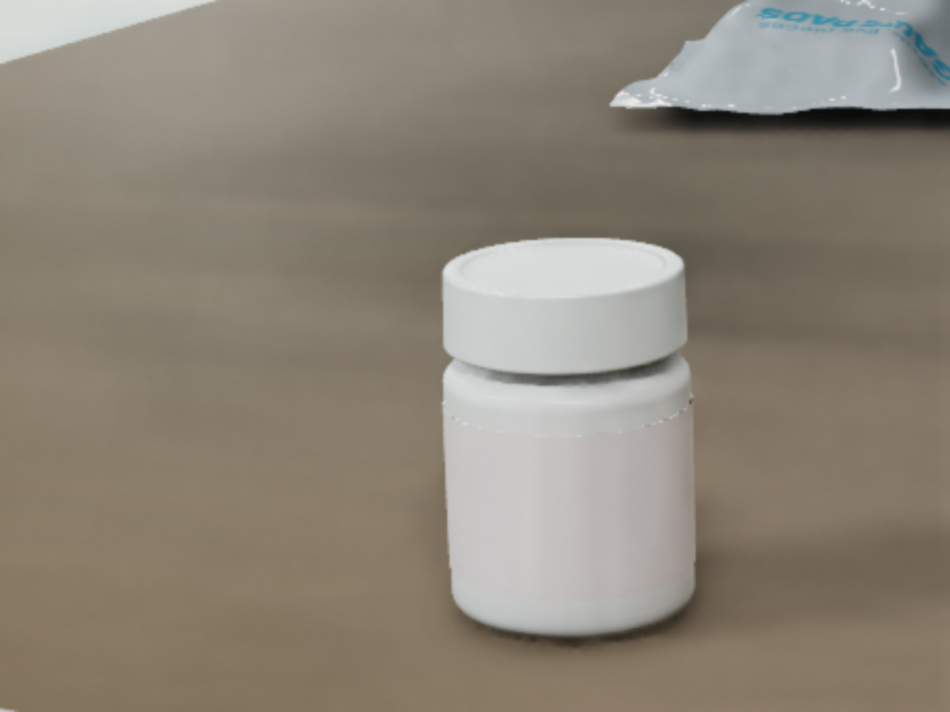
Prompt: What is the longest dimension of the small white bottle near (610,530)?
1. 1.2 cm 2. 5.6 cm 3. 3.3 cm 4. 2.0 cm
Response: 2. 5.6 cm

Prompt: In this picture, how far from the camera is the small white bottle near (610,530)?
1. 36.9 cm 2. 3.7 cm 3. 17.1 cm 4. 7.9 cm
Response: 1. 36.9 cm

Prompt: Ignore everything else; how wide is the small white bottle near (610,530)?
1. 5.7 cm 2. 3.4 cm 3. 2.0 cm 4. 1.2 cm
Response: 2. 3.4 cm

